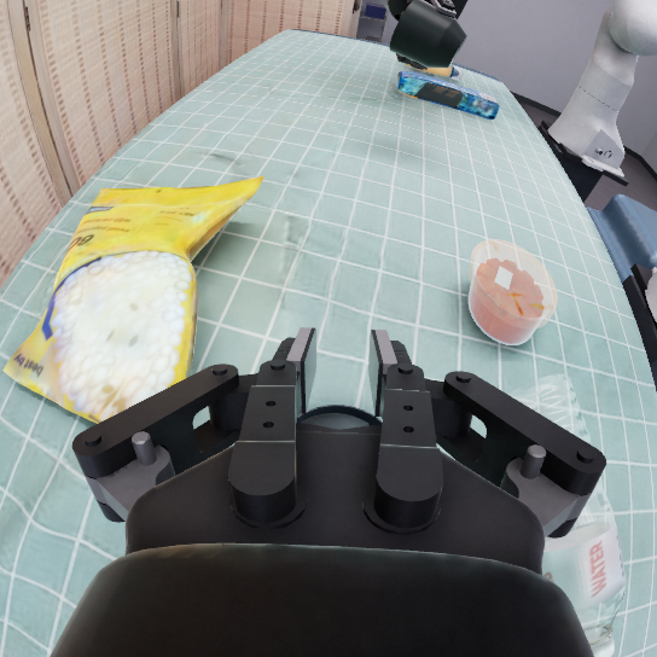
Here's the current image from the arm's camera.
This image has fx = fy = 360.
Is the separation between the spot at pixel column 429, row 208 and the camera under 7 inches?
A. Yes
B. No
B
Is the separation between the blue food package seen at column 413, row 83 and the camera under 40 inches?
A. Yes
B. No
A
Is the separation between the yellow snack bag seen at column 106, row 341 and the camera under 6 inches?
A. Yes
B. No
B
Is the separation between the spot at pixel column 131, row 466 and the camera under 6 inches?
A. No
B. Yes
B
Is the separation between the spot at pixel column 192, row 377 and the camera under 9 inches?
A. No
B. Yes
B
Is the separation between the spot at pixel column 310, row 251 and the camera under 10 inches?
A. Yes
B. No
B
